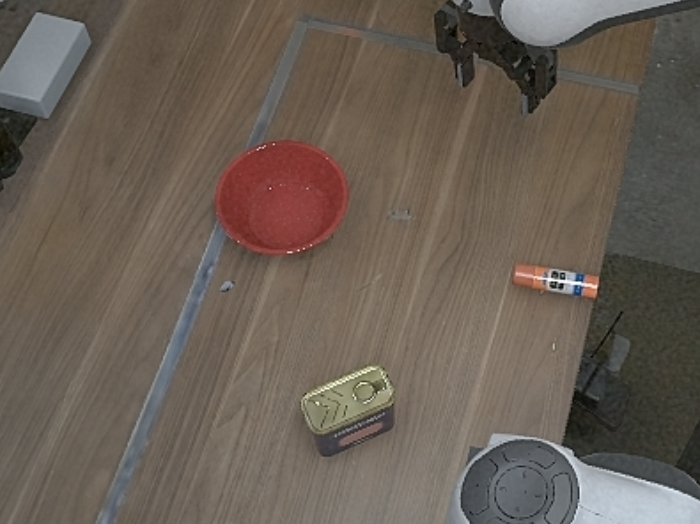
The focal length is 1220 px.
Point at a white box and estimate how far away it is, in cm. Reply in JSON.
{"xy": [46, 53], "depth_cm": 166.3}
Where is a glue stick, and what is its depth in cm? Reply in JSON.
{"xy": [543, 278], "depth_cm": 148.9}
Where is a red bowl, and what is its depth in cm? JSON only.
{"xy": [272, 209], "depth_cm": 154.6}
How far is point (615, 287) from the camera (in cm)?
248.8
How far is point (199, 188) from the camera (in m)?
1.558
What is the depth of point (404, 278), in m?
1.507
